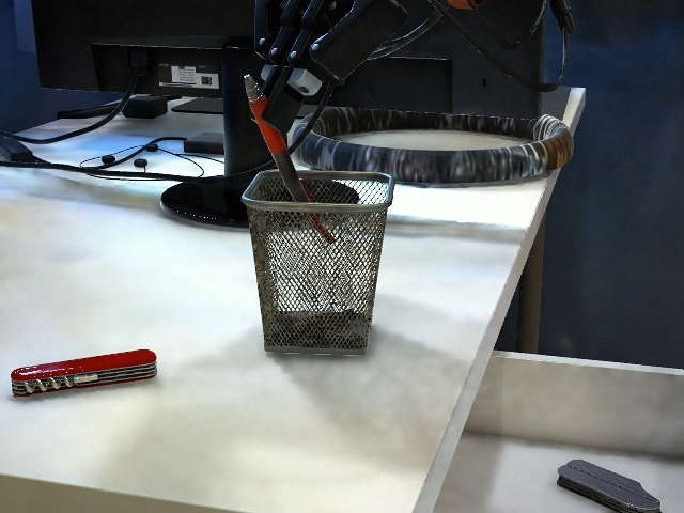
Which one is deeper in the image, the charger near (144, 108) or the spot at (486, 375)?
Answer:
the charger near (144, 108)
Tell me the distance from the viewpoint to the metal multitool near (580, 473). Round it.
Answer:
roughly 81 cm
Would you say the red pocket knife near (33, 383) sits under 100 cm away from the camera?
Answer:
yes
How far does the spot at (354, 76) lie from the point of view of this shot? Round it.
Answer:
roughly 103 cm
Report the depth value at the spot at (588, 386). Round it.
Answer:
roughly 87 cm
